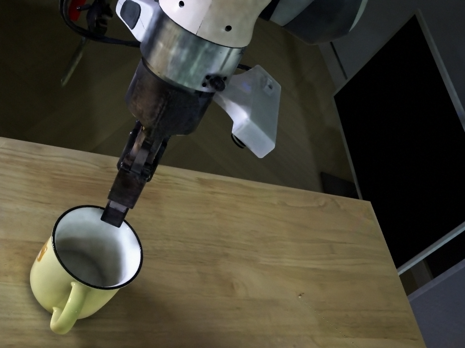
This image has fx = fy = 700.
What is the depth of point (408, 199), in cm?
193.3
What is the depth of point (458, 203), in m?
1.779
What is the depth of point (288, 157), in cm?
228.3
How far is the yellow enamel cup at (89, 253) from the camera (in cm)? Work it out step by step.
Actual span ≈ 11.9 cm
Edges: (36, 299), (127, 222)
Span in pixels = sqrt((127 - 36)^2 + (299 - 222)^2) = 119 px
Distance from the camera = focal length * actual span / span in pixels = 700 * 11.9 / 119 = 70.0 cm
